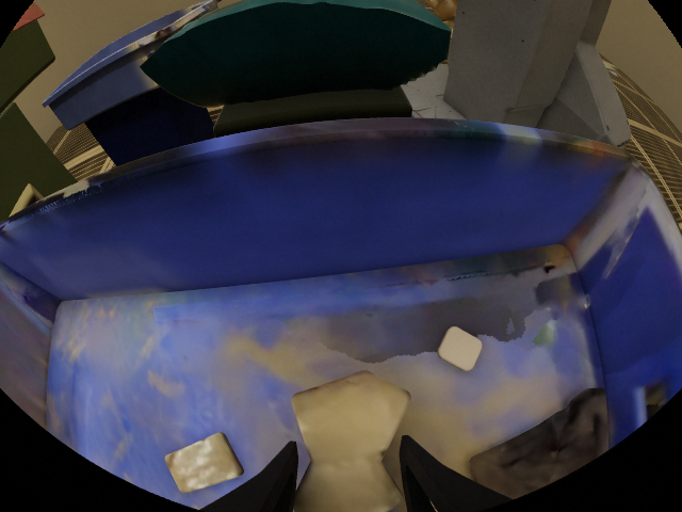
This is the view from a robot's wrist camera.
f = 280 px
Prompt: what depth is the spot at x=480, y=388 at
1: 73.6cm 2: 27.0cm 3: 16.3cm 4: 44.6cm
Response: 3

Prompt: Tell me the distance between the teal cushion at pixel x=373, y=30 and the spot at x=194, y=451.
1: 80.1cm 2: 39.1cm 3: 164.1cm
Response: 2

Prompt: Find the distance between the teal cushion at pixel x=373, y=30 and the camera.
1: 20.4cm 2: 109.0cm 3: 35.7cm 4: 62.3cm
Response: 1

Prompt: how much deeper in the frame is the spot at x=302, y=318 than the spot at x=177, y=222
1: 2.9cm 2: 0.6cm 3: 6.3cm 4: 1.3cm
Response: 3

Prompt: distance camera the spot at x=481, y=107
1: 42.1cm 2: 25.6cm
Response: 1

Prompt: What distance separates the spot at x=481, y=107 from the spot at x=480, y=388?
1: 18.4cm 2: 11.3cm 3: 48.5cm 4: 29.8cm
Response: 3

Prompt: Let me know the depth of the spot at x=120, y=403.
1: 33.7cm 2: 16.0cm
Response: 2

